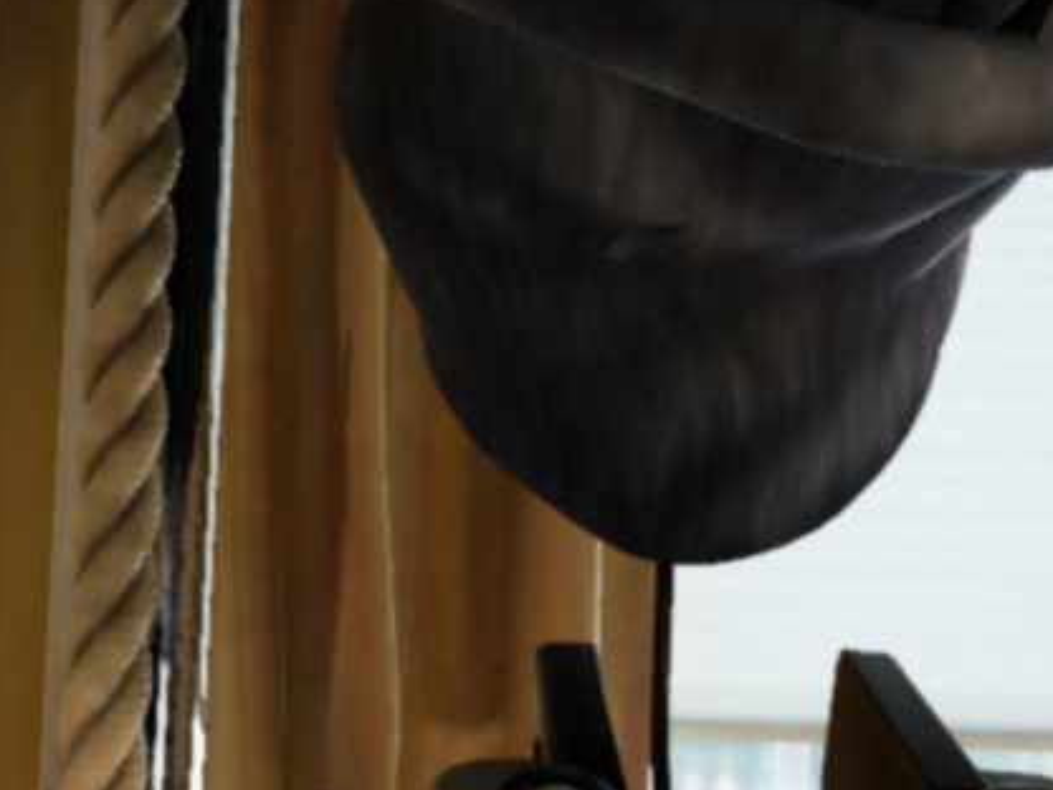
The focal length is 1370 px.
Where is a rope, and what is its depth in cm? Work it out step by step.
Pixel: (137, 72)
Endpoints: (73, 445), (158, 450)
Span in pixels = sqrt((158 - 73)^2 + (450 - 445)^2) = 85 px
Actual span ≈ 1.1 cm
Depth = focal length * actual span / span in pixels = 1370 * 1.1 / 85 = 17.7 cm
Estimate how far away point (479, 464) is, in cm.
103.2
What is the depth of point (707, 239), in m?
0.137
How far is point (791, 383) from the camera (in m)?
0.148
